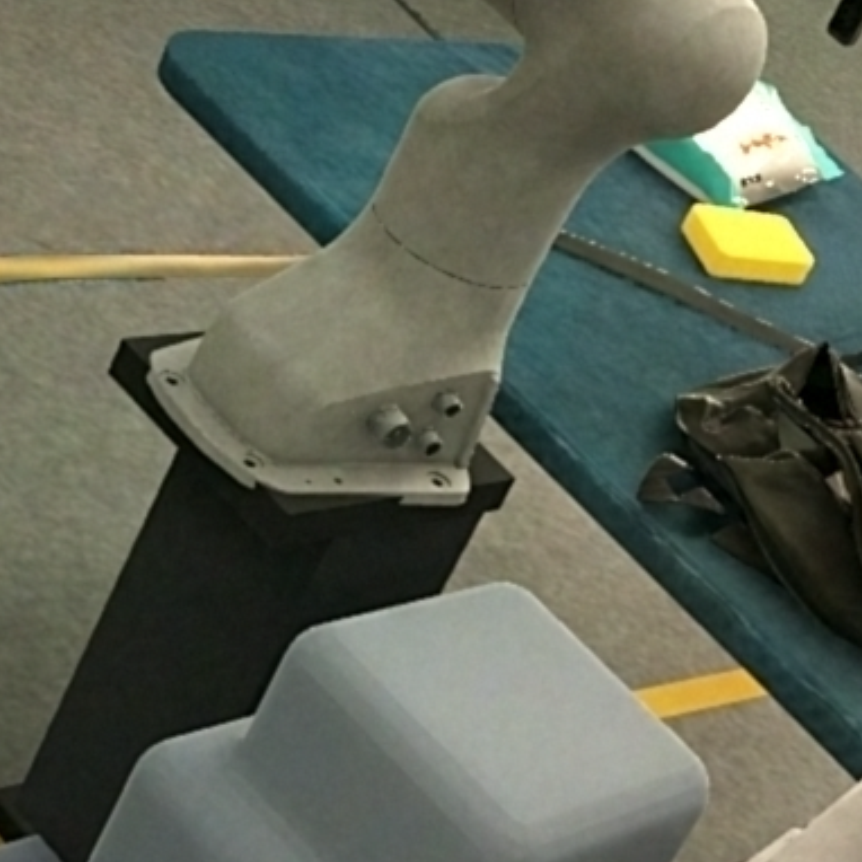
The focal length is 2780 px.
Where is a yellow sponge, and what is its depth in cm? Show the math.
Location: (707, 229)
Endpoints: (686, 237), (809, 256)
Span in pixels = √((809 - 686)² + (256 - 237)²) = 124 px
Actual span ≈ 10.7 cm
Depth = focal length × actual span / span in pixels = 2780 × 10.7 / 124 = 239.9 cm
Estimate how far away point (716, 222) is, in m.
2.283
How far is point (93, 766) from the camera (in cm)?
189.8
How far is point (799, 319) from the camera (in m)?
2.282
